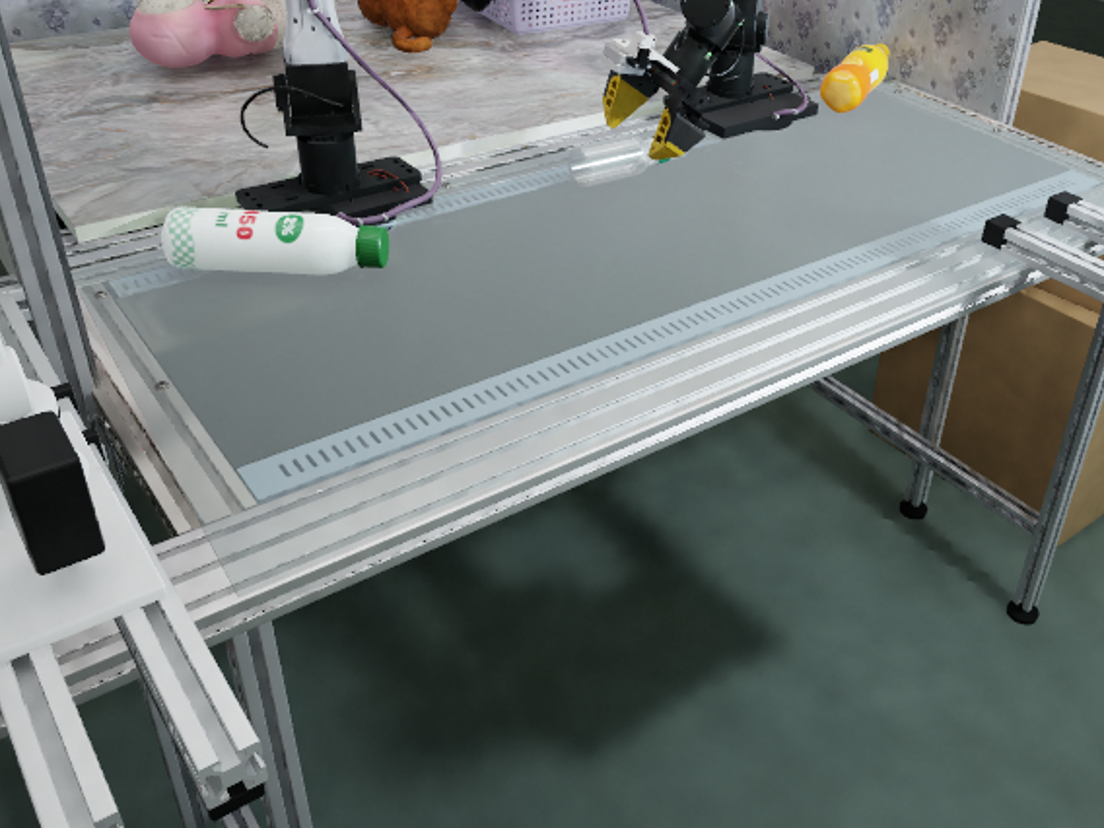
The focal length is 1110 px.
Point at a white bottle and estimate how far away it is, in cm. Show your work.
Location: (236, 238)
Edge pixels: (161, 236), (355, 245)
Size in the image = √((355 − 161)² + (245 − 236)²) = 194 px
Real size ≈ 18.7 cm
Depth = focal length × real size / size in the image = 1110 × 18.7 / 194 = 107.0 cm
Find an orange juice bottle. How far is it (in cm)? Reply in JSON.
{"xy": [834, 88], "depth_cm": 158.0}
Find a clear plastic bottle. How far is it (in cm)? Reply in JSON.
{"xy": [595, 160], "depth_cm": 131.7}
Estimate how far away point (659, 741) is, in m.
1.608
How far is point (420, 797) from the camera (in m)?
1.511
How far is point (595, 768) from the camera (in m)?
1.563
